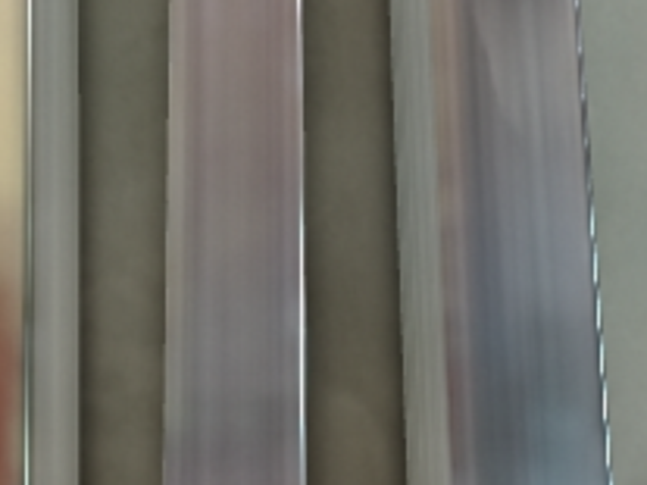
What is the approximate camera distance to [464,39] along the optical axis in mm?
196

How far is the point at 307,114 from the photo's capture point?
0.778 feet

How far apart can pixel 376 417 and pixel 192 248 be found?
10.0 cm

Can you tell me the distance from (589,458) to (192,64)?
0.188 m

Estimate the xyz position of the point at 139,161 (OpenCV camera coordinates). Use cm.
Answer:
(-7.9, -3.3, 22.3)

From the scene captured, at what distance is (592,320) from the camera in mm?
185

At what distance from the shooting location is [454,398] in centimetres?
17.7

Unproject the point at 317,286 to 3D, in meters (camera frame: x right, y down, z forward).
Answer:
(-0.005, 0.019, 0.227)

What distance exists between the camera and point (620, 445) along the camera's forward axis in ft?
0.772

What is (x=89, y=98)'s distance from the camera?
0.735 feet

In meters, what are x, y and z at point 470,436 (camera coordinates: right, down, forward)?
(0.043, 0.061, 0.176)

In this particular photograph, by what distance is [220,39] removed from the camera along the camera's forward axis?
209 millimetres

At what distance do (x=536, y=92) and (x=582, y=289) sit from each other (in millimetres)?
65

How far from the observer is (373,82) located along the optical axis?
0.244 meters

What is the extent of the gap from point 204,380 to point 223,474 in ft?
0.109

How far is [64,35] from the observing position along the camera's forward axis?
20.5 cm

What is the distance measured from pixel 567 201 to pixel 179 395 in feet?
0.470

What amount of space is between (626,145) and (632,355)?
0.284 feet
